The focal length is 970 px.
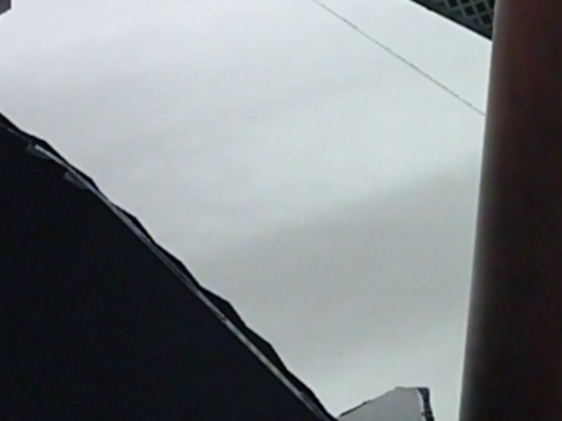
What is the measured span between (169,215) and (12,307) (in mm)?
330

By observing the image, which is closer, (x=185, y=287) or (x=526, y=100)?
(x=185, y=287)

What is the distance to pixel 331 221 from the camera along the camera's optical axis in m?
0.34

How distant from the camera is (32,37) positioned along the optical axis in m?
0.47

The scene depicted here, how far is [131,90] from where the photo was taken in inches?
16.77

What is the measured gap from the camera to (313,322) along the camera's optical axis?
0.30 meters

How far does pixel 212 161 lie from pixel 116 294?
0.35m

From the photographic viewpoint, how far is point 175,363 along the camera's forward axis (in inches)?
0.93

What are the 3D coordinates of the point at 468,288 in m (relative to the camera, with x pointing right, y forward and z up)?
(0.060, 0.307, -0.025)

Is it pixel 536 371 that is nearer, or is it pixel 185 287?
pixel 185 287

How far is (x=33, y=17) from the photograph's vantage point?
1.615 ft

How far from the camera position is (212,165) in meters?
0.38

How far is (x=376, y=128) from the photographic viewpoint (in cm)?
38.9

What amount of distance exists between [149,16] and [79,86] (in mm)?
72

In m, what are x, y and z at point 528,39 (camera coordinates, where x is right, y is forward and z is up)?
(0.011, 0.043, 0.008)

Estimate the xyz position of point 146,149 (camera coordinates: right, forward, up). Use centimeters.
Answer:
(-5.3, 38.7, 2.4)

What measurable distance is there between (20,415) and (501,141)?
32 mm

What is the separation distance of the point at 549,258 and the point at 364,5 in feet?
1.47

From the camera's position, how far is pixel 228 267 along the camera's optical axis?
324mm
